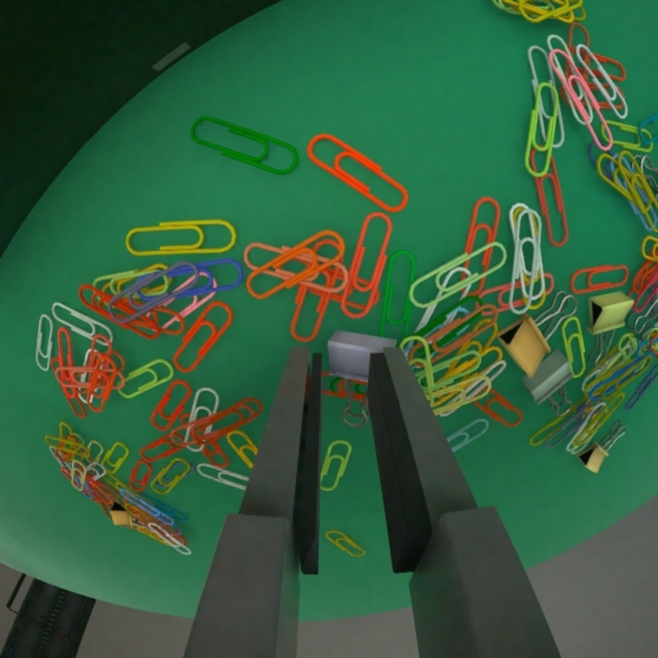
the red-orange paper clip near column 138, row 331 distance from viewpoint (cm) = 8.5
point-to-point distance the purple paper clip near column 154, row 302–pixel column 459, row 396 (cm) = 9.2
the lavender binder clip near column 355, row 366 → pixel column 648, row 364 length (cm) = 11.4
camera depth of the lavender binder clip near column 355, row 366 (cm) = 8.6
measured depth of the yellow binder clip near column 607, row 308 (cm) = 7.8
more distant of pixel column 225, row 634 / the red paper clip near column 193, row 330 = red paper clip near column 193, row 330
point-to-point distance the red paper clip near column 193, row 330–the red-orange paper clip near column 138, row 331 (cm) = 1.7
